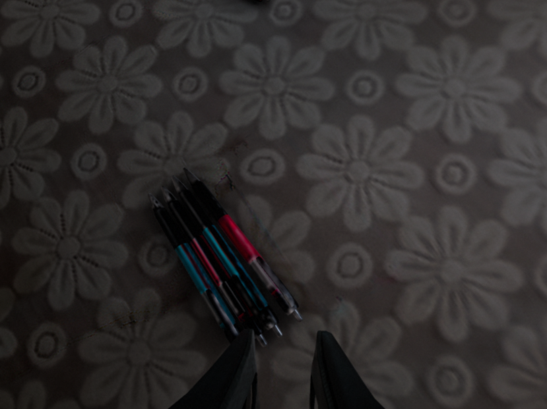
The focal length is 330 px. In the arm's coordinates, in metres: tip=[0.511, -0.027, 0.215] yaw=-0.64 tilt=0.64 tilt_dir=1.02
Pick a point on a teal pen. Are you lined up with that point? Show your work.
Teal pen: pixel (208, 290)
Spot straight below the gripper: (302, 319)
Error right in the picture ~ -0.064 m
Error up in the picture ~ 0.019 m
Picture right, in the arm's axes = (cos(yaw), sin(yaw)) = (cos(-0.64), sin(-0.64)) = (0.802, -0.597)
Picture up, in the arm's axes = (-sin(yaw), cos(yaw)) = (0.597, 0.802)
Move = error right * picture right + error up * picture up = -0.064 * (0.802, -0.597) + 0.019 * (0.597, 0.802) = (-0.040, 0.053) m
Goal = tip + move = (0.511, -0.027) + (-0.040, 0.053) = (0.471, 0.026) m
Length of the move = sqrt((-0.040)**2 + 0.053**2) = 0.066 m
Lined up (within 0.02 m)? 0.066 >= 0.02, so no
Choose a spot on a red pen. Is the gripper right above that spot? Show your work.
Red pen: pixel (233, 293)
Spot straight below the gripper: (302, 319)
Error right in the picture ~ -0.047 m
Error up in the picture ~ 0.016 m
Picture right, in the arm's axes = (cos(yaw), sin(yaw)) = (cos(-0.64), sin(-0.64)) = (0.802, -0.597)
Picture up, in the arm's axes = (-sin(yaw), cos(yaw)) = (0.597, 0.802)
Move = error right * picture right + error up * picture up = -0.047 * (0.802, -0.597) + 0.016 * (0.597, 0.802) = (-0.028, 0.041) m
Goal = tip + move = (0.511, -0.027) + (-0.028, 0.041) = (0.483, 0.014) m
Length of the move = sqrt((-0.028)**2 + 0.041**2) = 0.050 m
Lined up (within 0.02 m)? 0.050 >= 0.02, so no
